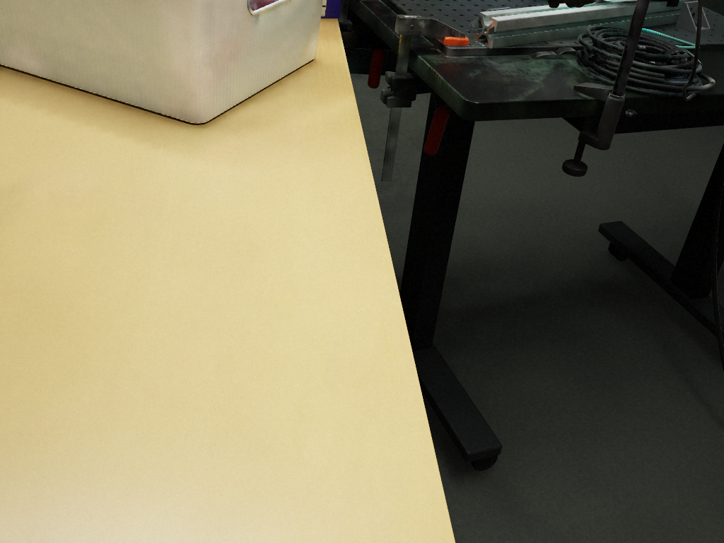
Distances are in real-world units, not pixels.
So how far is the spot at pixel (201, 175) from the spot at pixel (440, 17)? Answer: 23.8 inches.
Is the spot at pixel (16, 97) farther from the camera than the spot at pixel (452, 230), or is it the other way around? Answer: The spot at pixel (452, 230).
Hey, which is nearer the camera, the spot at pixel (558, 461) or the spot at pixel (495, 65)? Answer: The spot at pixel (495, 65).
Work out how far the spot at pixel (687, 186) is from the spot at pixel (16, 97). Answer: 86.8 inches.
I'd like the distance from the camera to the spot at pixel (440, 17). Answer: 46.7 inches.
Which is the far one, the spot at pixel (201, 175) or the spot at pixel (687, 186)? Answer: The spot at pixel (687, 186).
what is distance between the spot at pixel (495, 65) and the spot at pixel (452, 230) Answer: 16.1 inches.
